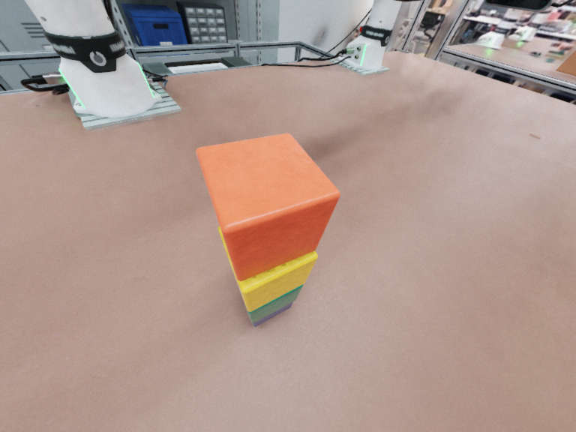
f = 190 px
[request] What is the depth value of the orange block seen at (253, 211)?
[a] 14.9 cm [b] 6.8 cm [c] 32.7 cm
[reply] b
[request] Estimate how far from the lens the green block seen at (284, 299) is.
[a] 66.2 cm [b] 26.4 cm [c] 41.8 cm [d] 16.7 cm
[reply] d
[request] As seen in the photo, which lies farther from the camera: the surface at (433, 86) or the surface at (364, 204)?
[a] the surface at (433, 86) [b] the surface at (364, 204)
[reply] a
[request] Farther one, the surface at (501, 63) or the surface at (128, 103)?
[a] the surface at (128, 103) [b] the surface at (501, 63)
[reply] b
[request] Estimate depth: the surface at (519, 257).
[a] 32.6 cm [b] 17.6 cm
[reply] a
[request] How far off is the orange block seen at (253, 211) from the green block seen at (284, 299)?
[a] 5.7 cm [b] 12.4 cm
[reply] b
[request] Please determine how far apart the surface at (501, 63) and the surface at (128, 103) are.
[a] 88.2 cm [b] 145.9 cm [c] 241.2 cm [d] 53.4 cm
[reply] c
